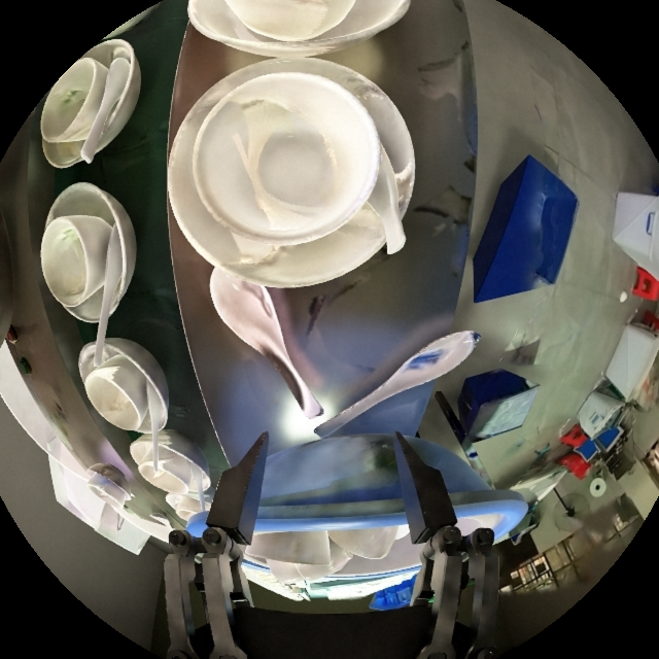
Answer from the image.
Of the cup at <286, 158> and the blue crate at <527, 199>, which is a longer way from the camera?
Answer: blue crate
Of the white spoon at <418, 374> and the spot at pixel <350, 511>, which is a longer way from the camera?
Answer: white spoon at <418, 374>
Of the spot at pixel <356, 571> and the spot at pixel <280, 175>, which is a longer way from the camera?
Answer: spot at pixel <356, 571>
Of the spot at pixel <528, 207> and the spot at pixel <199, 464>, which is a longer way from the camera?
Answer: spot at pixel <528, 207>
